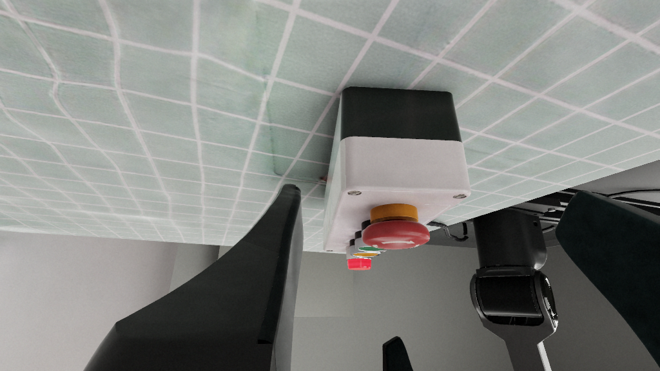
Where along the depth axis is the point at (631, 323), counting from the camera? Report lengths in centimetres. 9.1 cm
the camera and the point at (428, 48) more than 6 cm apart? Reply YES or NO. YES
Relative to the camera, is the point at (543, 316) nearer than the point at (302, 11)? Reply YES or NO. NO
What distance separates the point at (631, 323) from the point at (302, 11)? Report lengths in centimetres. 15.9 cm
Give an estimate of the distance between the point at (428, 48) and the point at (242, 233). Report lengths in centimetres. 46.3 cm
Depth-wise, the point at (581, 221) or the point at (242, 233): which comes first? The point at (581, 221)
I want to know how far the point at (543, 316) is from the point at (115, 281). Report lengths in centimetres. 150.8 cm
